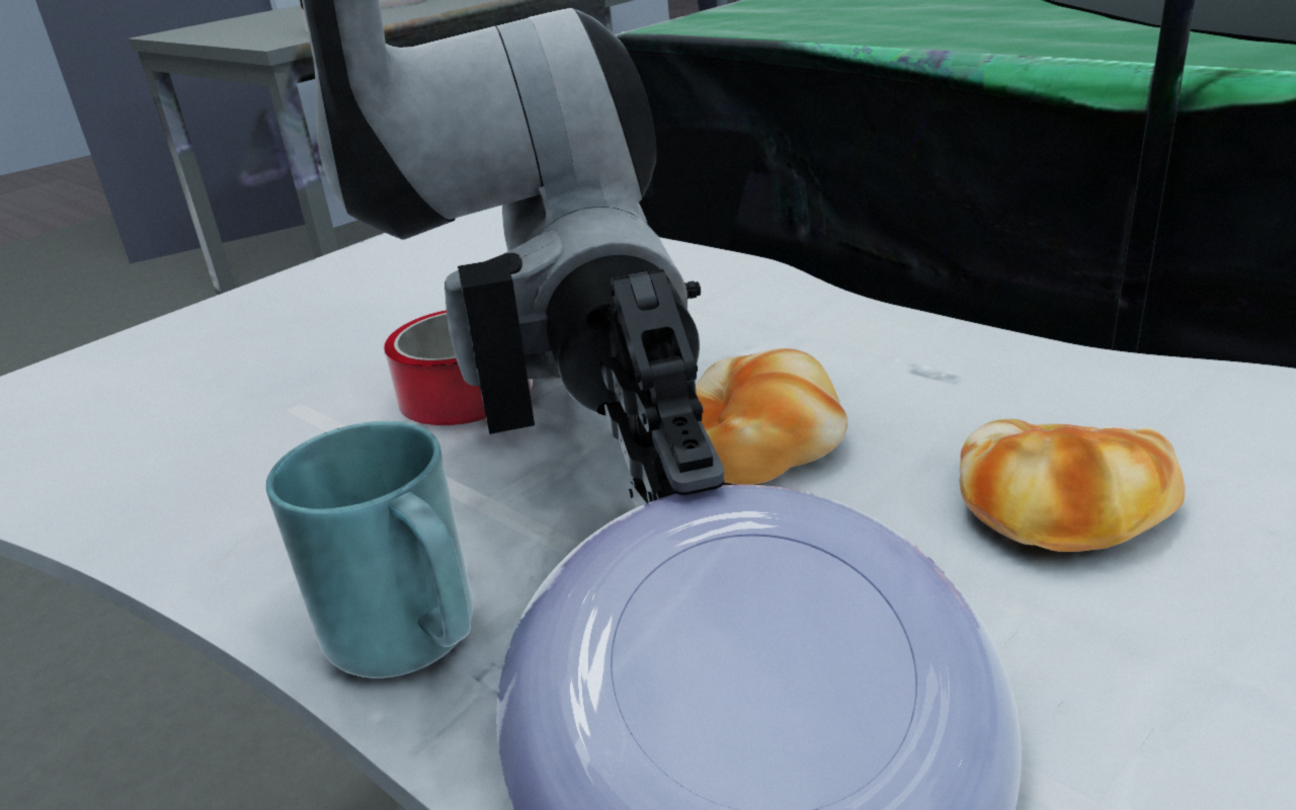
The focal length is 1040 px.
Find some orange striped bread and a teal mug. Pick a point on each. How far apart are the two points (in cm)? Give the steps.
Orange striped bread: at (1053, 498), depth: about 49.2 cm
Teal mug: at (387, 608), depth: about 45.6 cm
Gap in the image plane: about 30.9 cm
Depth gap = 49.2 - 45.6 = 3.6 cm
Straight-line distance = sqrt(gap in the image plane^2 + depth gap^2) = sqrt(30.9^2 + 3.6^2) = 31.1 cm
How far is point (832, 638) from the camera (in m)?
0.384
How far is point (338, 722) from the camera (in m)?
0.462
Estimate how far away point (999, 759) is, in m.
0.364
